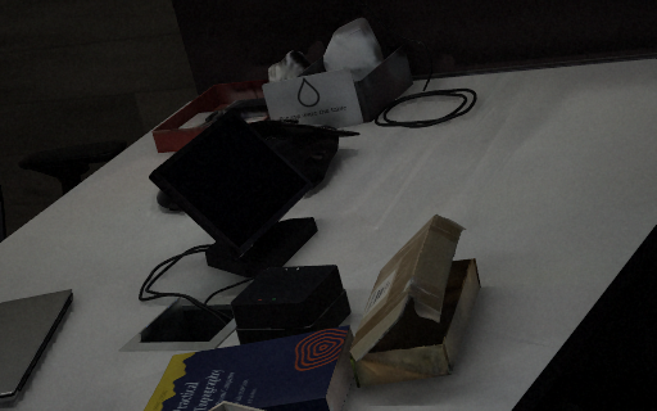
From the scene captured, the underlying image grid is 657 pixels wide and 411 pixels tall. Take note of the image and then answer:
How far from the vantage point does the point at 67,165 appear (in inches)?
144.51

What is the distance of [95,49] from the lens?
4.17m

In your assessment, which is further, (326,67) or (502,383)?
(326,67)

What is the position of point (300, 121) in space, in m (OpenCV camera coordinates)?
(-0.049, -0.150, 3.271)

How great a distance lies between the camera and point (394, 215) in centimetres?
278.6

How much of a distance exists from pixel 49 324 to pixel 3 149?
183.5 centimetres

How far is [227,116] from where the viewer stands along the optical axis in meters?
2.81

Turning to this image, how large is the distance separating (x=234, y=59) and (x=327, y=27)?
0.23 metres

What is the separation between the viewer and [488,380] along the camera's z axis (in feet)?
7.17

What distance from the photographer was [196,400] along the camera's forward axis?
222.9 cm

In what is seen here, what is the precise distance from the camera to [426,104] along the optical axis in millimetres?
3269

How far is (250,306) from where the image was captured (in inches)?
94.62

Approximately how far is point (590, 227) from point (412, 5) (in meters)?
0.94

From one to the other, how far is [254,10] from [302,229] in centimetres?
88.2

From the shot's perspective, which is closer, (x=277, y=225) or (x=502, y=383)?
(x=502, y=383)

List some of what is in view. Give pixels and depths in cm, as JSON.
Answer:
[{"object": "brown cardboard box", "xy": [418, 321], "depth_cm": 238.5}, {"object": "chair", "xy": [77, 159], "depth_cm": 365.2}, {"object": "touch panel", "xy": [248, 204], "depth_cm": 270.3}]

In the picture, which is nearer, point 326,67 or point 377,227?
point 377,227

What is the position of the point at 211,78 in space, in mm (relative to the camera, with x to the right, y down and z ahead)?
(-233, -251, 3647)
